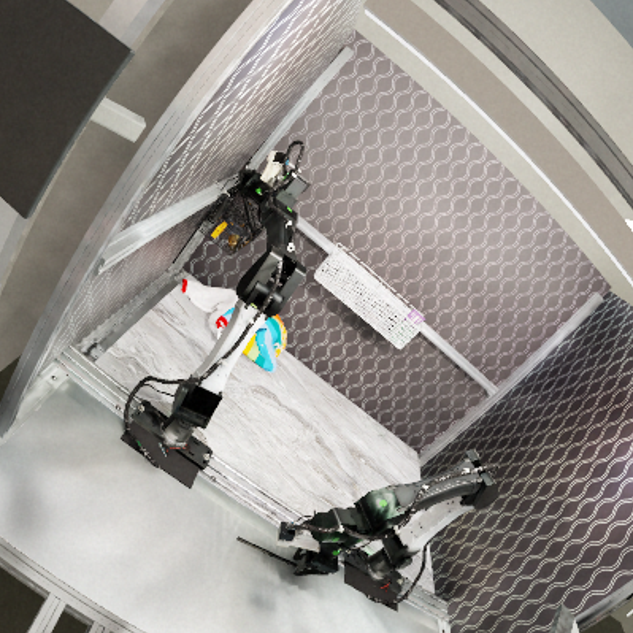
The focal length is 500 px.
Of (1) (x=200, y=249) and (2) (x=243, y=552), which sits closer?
(2) (x=243, y=552)

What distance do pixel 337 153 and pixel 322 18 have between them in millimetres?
812

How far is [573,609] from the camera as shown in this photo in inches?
34.79

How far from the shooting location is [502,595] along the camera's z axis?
3.581 feet

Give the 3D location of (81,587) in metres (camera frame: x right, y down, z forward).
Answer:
(-0.369, 0.417, 0.644)

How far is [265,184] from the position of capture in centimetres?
126.5

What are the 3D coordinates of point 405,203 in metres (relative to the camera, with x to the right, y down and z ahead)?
(0.293, -0.375, 1.626)

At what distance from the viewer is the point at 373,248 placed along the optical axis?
168.9 centimetres

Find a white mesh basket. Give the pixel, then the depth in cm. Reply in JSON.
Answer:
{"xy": [341, 294], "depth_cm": 164.6}

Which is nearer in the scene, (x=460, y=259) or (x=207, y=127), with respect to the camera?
(x=207, y=127)

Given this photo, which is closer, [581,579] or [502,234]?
[581,579]

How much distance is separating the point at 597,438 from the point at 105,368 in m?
1.265

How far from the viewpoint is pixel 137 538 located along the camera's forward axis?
31.25 inches

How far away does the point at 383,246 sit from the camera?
168.4cm

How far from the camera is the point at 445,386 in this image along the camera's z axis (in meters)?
1.834

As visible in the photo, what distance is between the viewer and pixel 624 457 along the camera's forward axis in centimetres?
105.7

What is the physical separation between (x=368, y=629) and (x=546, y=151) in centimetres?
101.9

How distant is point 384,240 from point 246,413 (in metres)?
0.749
